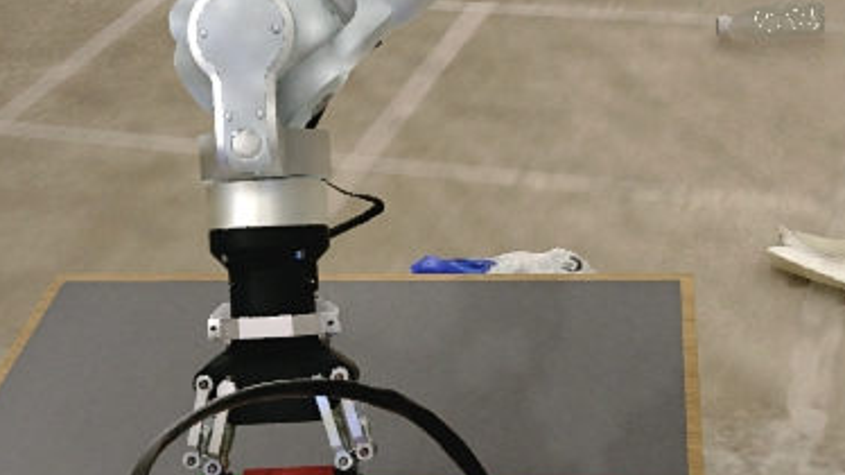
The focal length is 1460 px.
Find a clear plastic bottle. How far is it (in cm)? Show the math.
Location: (755, 19)
Endpoints: (716, 26), (824, 17)
Size in the image = sqrt((824 - 716)^2 + (26 - 17)^2) = 108 px
Real size: about 17.3 cm
Distance = focal length * real size / size in the image = 1460 * 17.3 / 108 = 233.9 cm
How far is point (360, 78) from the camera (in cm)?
237.9
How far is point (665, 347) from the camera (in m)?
1.26
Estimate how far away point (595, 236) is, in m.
1.90
